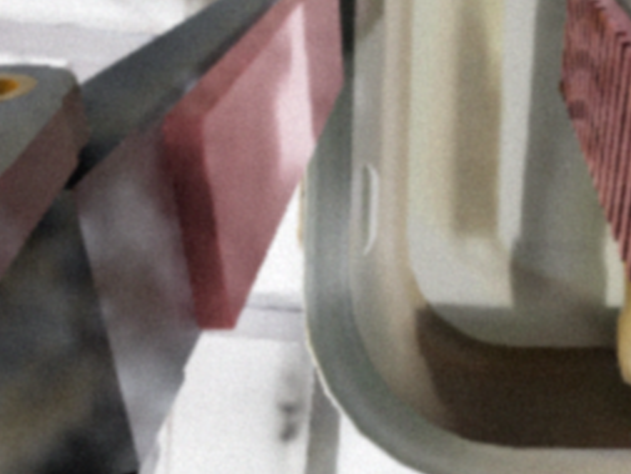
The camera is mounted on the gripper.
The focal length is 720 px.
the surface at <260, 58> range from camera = 75 mm
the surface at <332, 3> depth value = 115 mm
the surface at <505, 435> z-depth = 159 mm
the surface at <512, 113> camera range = 198 mm
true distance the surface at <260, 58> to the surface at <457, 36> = 138 mm
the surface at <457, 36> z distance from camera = 199 mm
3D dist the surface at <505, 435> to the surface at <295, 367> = 699 mm
